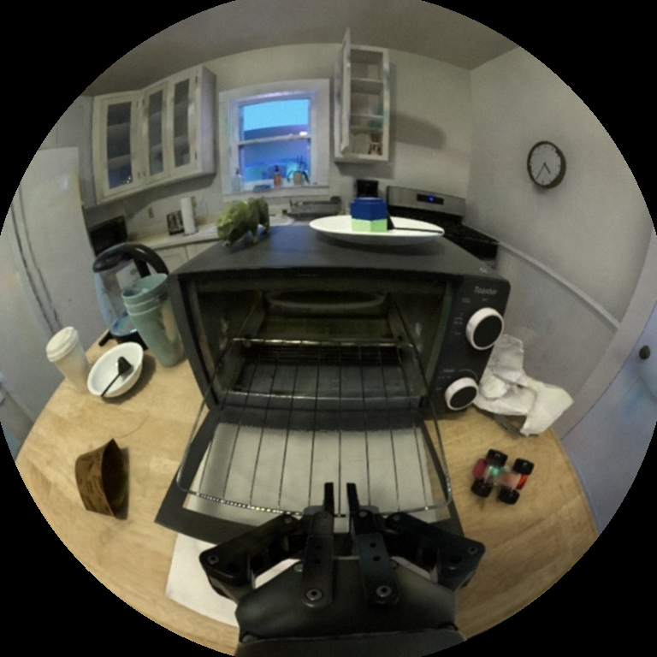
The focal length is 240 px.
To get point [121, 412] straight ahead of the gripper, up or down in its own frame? down
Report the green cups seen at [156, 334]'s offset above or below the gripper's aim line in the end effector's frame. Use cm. up by 12.6 centimetres
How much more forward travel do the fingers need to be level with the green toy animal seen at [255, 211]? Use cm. about 9.1 centimetres
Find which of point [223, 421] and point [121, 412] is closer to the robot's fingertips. point [223, 421]
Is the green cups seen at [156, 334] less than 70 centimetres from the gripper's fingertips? yes
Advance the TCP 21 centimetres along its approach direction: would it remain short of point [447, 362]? no
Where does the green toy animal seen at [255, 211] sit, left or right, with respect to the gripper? left
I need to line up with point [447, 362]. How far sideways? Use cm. right by 12.4 centimetres
